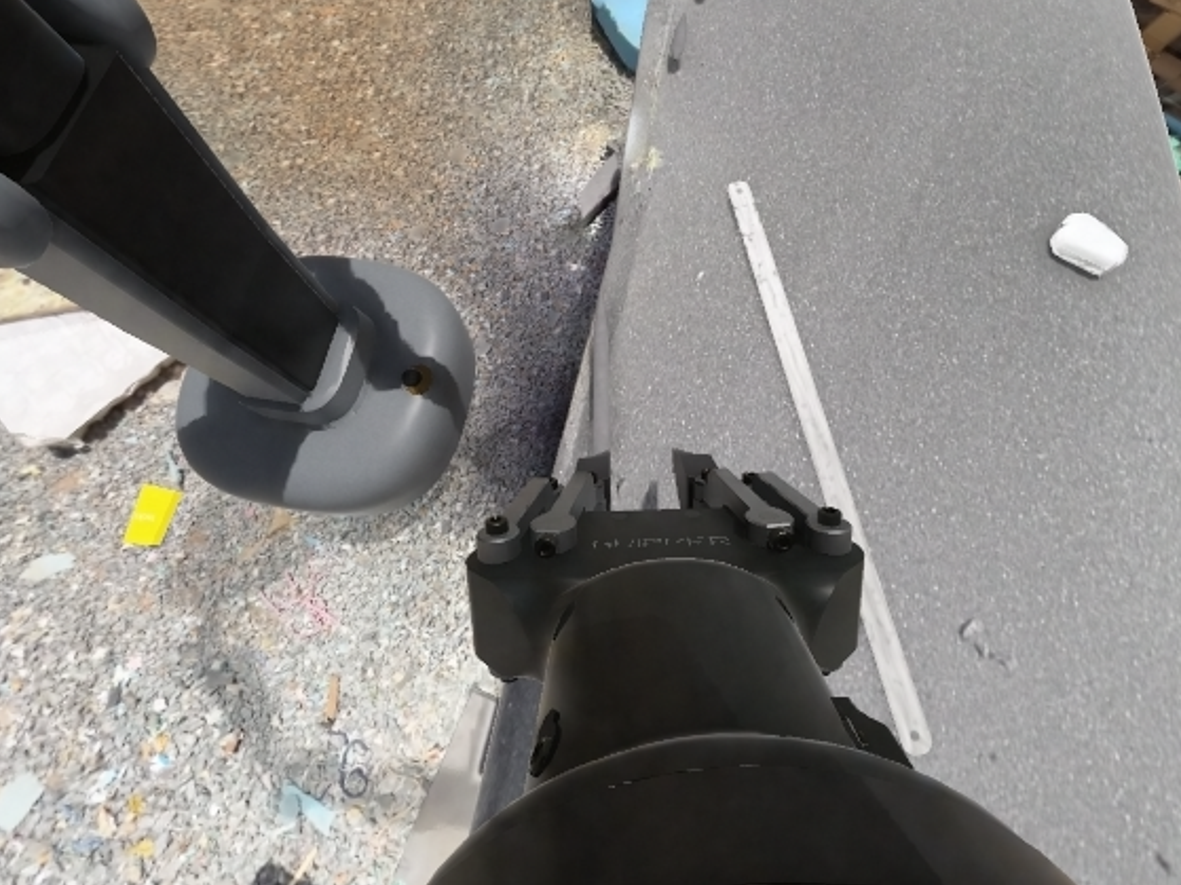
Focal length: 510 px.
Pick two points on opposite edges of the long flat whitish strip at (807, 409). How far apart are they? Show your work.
True size: about 30.3 cm
Endpoints: (733, 184), (920, 753)
Size in the image = sqrt((920 - 733)^2 + (753 - 184)^2) = 599 px
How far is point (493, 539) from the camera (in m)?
0.115
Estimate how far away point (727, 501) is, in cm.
14.3
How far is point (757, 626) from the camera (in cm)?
7.6
